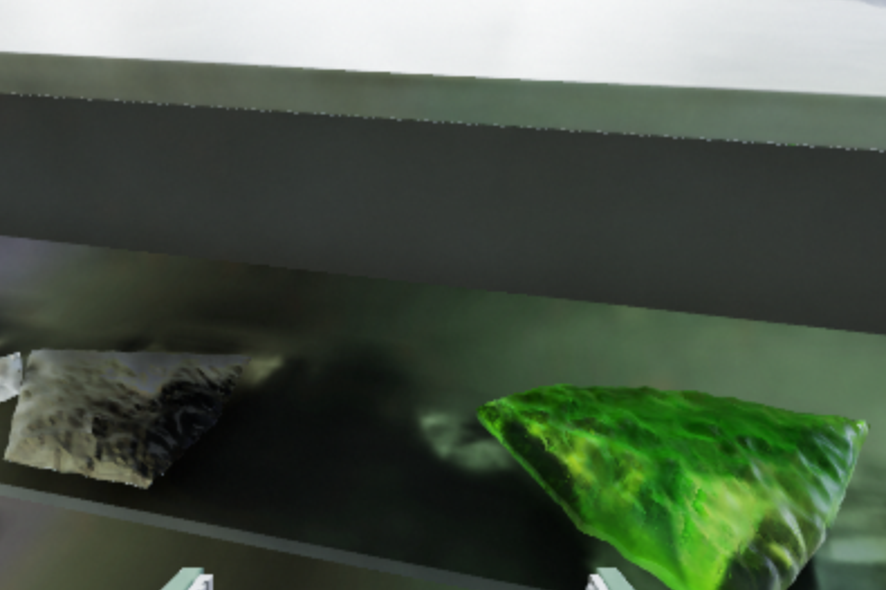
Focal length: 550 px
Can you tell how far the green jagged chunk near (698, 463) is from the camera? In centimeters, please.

Approximately 31.9 cm

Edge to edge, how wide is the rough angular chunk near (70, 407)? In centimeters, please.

Approximately 16.9 cm

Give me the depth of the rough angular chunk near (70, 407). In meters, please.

Approximately 0.448 m

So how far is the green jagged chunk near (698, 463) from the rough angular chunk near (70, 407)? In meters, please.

Approximately 0.467 m

